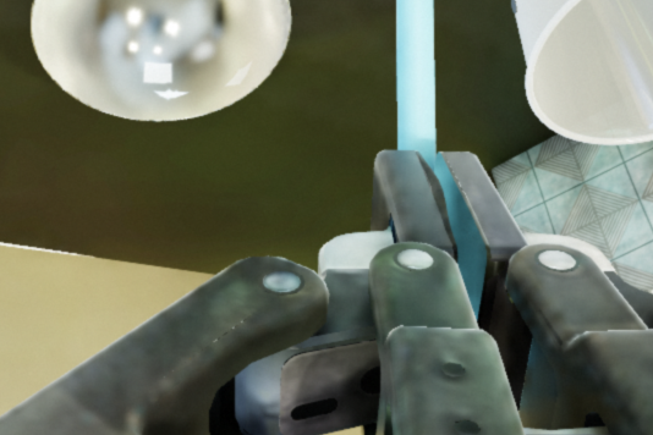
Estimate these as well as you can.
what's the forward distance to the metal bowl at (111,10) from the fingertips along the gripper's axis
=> About 34.4 cm.
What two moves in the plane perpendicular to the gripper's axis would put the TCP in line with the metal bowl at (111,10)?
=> 9.6 cm to the left, 5.6 cm down.
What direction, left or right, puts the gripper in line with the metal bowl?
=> Left.
